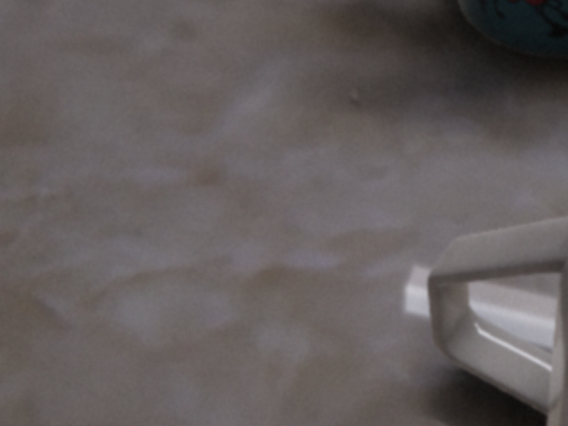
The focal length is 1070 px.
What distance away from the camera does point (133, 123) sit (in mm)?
386

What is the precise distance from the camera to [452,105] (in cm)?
36.1

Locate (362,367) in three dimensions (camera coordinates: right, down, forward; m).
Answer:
(0.022, 0.044, 0.304)

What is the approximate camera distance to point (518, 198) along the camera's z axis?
331 millimetres

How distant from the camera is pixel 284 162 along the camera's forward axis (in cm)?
35.9

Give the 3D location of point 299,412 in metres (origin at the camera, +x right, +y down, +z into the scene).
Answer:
(0.004, 0.055, 0.299)

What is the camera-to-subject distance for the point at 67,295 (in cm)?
34.1

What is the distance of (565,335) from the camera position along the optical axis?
0.681ft

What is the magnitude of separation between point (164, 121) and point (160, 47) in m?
0.041

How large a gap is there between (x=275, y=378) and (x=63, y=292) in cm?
8.0

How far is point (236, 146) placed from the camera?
1.209 feet

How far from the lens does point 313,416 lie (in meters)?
0.297

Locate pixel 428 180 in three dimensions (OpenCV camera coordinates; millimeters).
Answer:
(46, -10, 343)

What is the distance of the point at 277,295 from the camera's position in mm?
325

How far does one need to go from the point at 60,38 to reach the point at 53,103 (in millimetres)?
38
